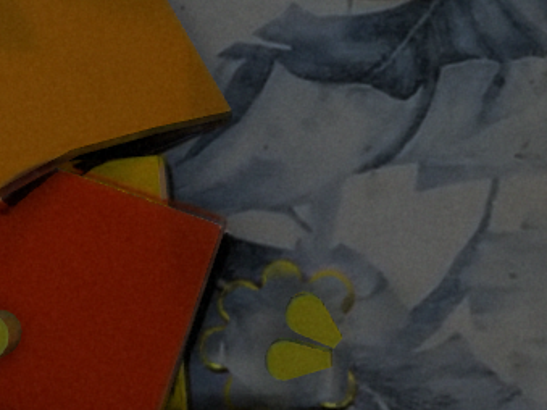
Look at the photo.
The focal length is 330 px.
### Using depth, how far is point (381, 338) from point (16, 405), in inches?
approx 4.2 in

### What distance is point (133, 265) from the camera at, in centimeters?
10.4 cm or so.

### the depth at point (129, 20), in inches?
It's 4.7 in away.

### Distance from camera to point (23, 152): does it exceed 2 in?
yes

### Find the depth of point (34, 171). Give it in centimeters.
10.6 cm, roughly.

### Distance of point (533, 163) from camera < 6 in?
yes

